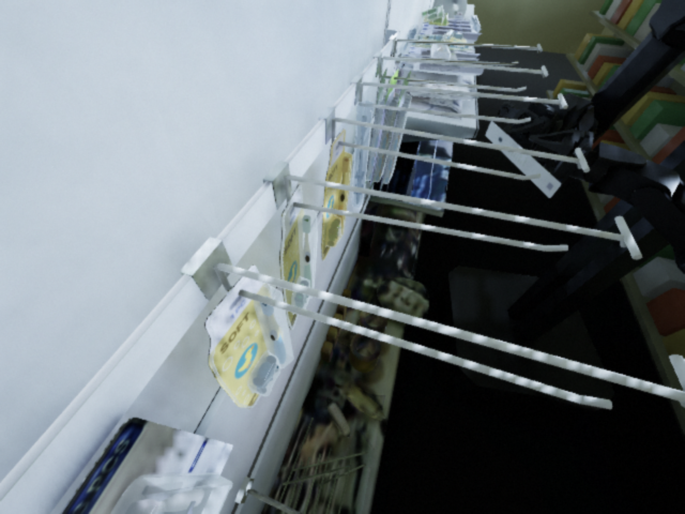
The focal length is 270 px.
Determine whether the hook rail at [124, 372] is positioned at a distance of less than 3 in from the camera. Answer: no
How far off is the wire hook at [331, 125] from whoever took this picture, in inches? Answer: From the lens, the wire hook at [331, 125] is about 14 in away.
What's the z-distance of the point at [323, 289] from the camera, in inches? Answer: The depth of the point at [323, 289] is 29 in.
